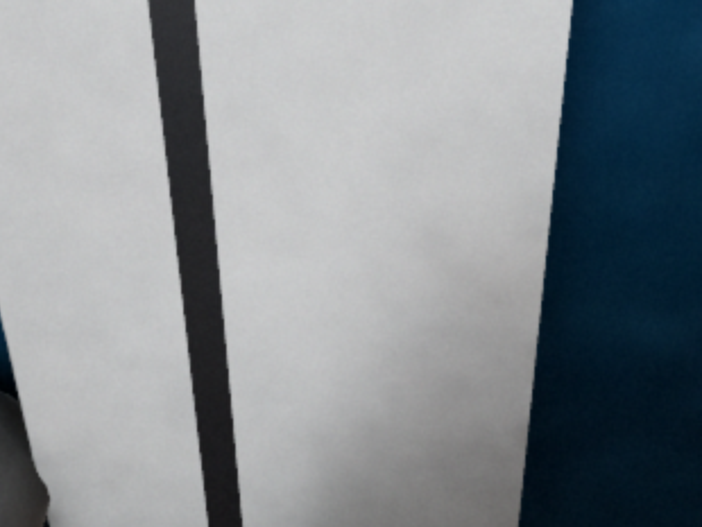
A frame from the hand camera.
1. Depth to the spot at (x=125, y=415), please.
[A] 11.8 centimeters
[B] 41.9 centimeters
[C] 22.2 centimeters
A
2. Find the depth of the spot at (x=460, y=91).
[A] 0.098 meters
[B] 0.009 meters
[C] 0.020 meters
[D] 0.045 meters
A
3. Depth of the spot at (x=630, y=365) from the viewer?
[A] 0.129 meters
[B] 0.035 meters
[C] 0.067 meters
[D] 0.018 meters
A
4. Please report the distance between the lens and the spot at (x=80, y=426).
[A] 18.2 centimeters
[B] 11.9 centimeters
B
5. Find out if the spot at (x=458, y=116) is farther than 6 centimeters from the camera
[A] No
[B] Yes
B
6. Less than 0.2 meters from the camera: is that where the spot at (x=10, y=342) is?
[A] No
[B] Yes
B
